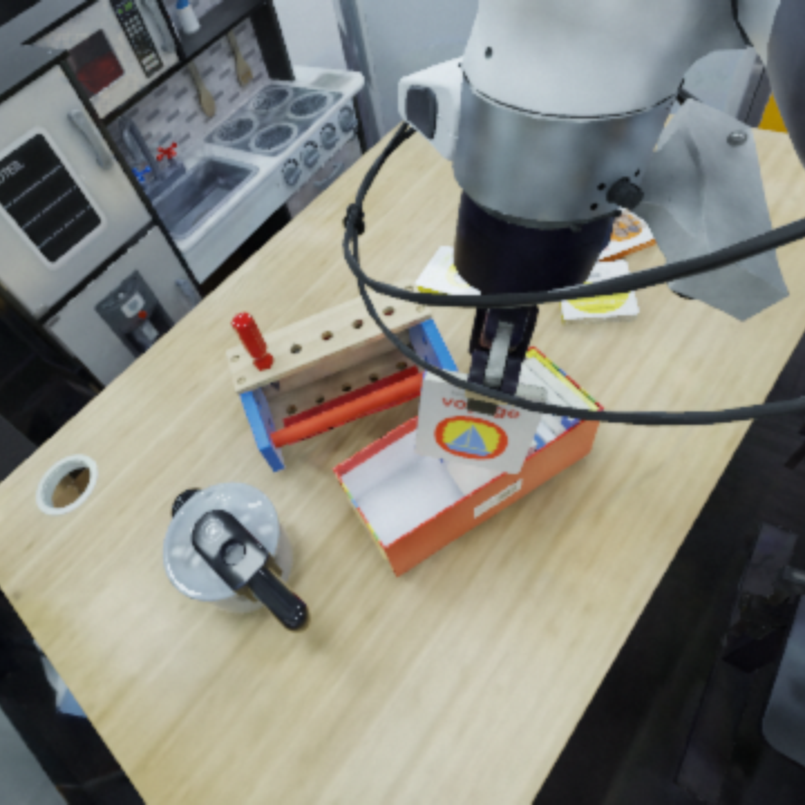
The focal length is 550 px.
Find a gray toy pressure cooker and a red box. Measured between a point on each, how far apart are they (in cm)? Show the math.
Gray toy pressure cooker: at (280, 602), depth ≈ 51.8 cm
Red box: at (396, 495), depth ≈ 65.5 cm
Gap in the image plane ≈ 14.8 cm
Depth gap = 65.5 − 51.8 = 13.7 cm
Total distance = √(gap in the image plane² + depth gap²) = √(14.8² + 13.7²) = 20.2 cm
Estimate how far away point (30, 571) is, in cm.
72.0
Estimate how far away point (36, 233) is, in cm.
88.6
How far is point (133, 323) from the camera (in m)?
1.063
